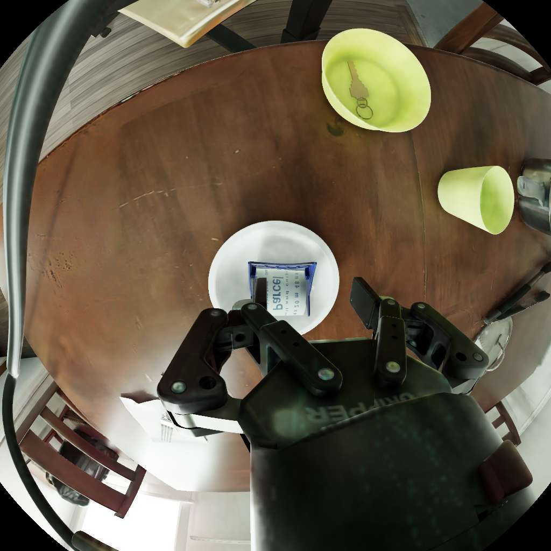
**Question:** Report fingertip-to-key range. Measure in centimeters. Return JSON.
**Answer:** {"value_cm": 22.0}

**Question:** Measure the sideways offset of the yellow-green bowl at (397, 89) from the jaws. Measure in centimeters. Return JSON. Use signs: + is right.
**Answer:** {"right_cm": 12.3}

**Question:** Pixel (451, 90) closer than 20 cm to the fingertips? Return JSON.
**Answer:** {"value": false}

